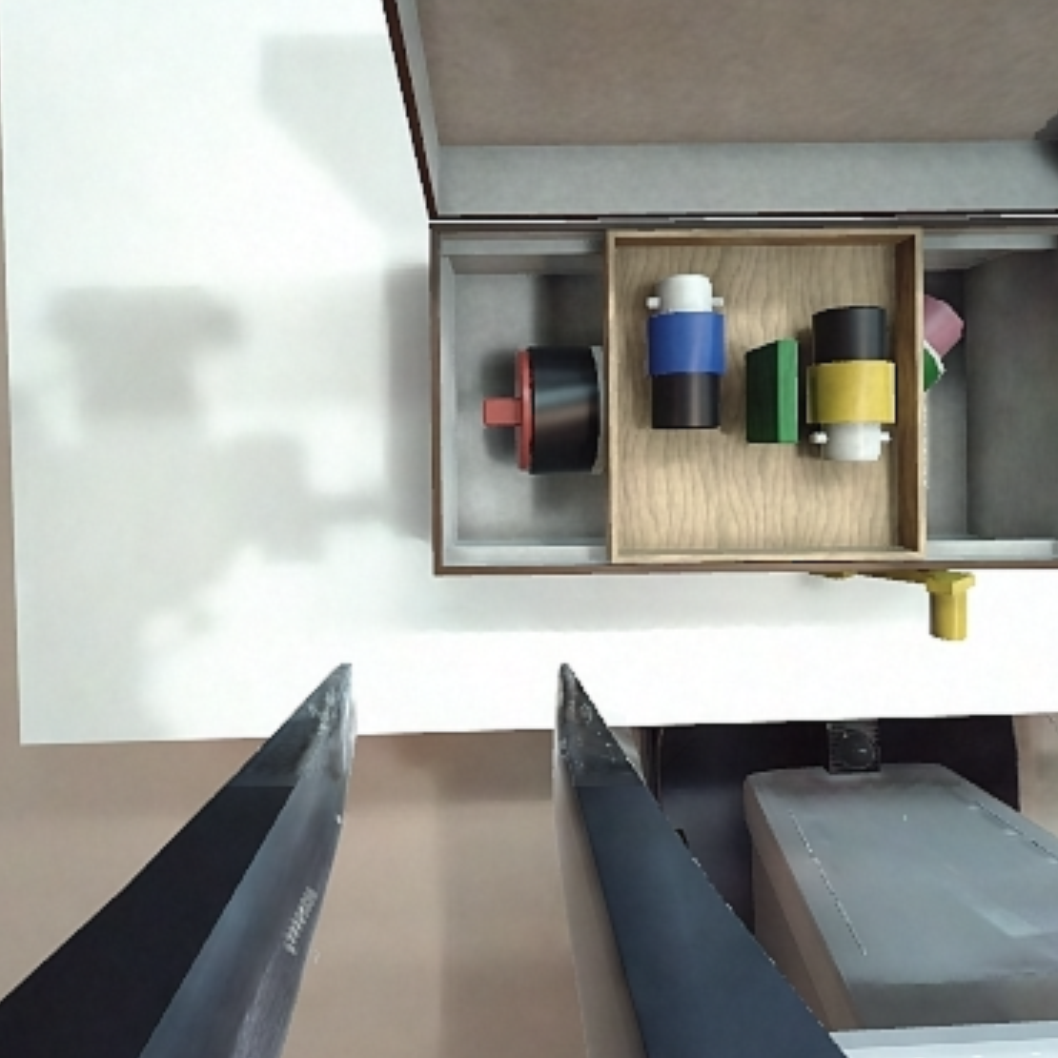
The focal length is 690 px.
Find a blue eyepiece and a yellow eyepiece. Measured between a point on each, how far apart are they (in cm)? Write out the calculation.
Blue eyepiece: pixel (679, 341), depth ≈ 27.1 cm
Yellow eyepiece: pixel (847, 376), depth ≈ 27.2 cm
Offset in the image plane ≈ 6.8 cm
Depth offset = 27.2 − 27.1 = 0.1 cm
Straight-line distance = √(offset in the image plane² + depth offset²) = √(6.8² + 0.1²) = 6.8 cm
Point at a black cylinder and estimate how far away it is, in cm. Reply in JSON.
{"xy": [507, 410], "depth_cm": 31.3}
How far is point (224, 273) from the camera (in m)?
0.371
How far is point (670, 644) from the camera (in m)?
0.372
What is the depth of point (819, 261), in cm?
30.1
